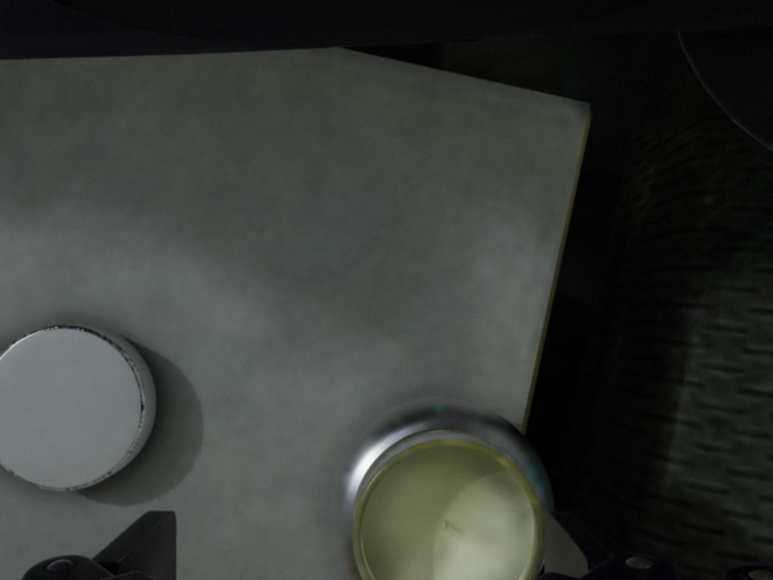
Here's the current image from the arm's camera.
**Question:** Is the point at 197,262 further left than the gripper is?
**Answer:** yes

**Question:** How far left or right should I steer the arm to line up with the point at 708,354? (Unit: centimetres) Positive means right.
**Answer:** +15.8

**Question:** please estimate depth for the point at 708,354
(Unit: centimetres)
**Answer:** 32.9

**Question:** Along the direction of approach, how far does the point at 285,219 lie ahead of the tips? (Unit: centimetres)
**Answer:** 10.4

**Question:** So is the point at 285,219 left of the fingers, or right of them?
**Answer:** left

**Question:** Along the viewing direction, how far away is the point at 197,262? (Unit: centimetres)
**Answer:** 28.4

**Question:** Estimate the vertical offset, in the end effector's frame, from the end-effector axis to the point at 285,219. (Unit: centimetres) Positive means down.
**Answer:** -9.4

